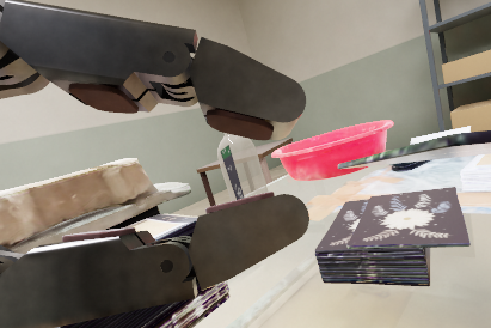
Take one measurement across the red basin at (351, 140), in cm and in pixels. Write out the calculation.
Real span ≈ 32.7 cm
Opposite edges: (284, 166), (385, 141)
Span in the image = √((385 − 284)² + (166 − 141)²) = 104 px
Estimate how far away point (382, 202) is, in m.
0.442
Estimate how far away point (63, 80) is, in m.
0.119
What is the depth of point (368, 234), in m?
0.355
